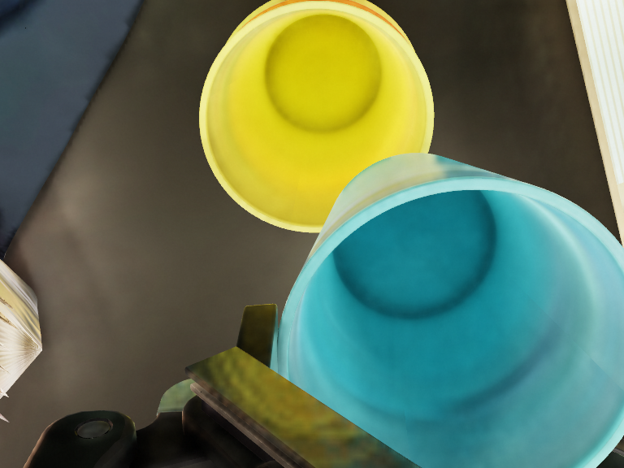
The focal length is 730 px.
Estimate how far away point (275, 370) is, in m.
0.146
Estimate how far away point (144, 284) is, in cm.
40.5
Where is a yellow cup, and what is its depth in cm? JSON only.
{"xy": [331, 77], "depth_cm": 31.9}
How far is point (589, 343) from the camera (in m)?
0.170
